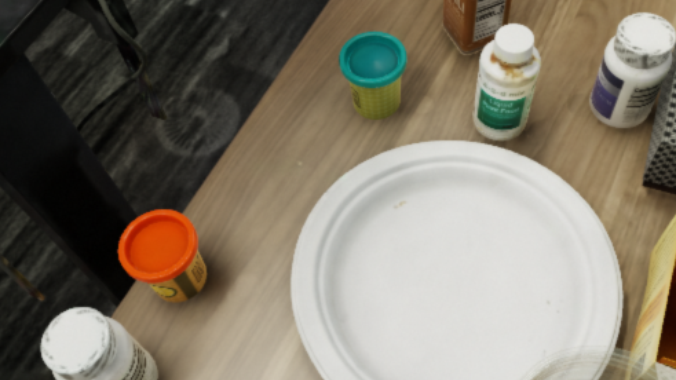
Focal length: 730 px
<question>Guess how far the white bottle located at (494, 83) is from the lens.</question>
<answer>It's 1.7 feet away.</answer>
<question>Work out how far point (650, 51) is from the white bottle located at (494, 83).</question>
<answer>Around 0.3 feet, point to point.</answer>
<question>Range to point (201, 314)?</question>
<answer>Roughly 1.7 feet from the viewpoint.</answer>
